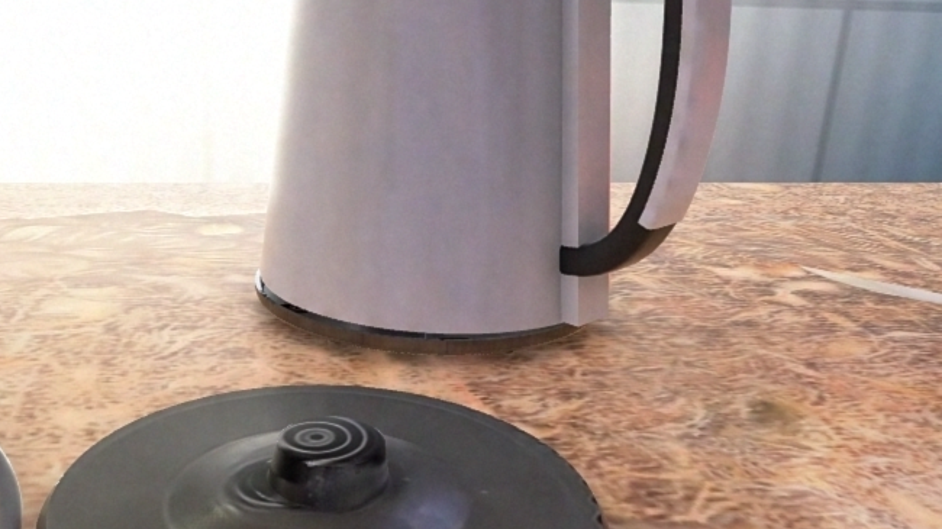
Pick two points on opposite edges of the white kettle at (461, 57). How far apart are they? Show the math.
Real span ≈ 17.2 cm
Edge pixels: (285, 37), (724, 87)
Span in the image = √((724 - 285)² + (87 - 37)²) = 442 px
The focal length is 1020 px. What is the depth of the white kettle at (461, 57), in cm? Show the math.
Depth = focal length × real span / span in the image = 1020 × 17.2 / 442 = 39.7 cm
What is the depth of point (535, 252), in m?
0.408
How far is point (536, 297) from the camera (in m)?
0.413
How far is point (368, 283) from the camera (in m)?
0.408
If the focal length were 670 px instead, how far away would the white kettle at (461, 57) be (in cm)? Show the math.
Depth = focal length × real span / span in the image = 670 × 17.2 / 442 = 26.1 cm
